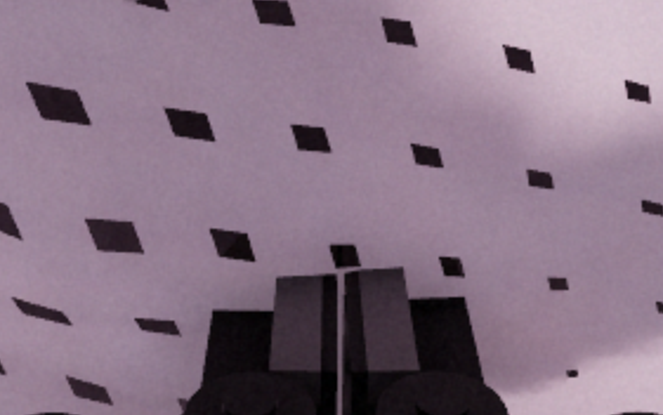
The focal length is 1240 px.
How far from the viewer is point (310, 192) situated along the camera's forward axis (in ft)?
0.434

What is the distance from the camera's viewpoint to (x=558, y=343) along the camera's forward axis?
0.472 feet

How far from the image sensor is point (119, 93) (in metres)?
0.124

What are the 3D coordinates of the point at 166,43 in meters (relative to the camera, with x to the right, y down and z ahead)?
(-0.016, -0.016, 0.122)

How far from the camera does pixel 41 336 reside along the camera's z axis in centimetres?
13.9

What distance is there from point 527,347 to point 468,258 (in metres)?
0.014

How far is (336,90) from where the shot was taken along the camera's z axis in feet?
0.418

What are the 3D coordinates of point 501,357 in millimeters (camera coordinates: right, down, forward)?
(19, 17, 145)

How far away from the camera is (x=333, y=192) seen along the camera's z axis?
13.3 cm

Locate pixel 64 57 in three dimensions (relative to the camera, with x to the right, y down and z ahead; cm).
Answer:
(-2.6, -1.5, 12.2)

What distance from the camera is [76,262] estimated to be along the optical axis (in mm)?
131

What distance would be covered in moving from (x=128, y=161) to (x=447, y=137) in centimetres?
3.3

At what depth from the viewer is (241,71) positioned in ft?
0.409

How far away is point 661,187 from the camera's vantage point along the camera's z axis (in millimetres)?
134
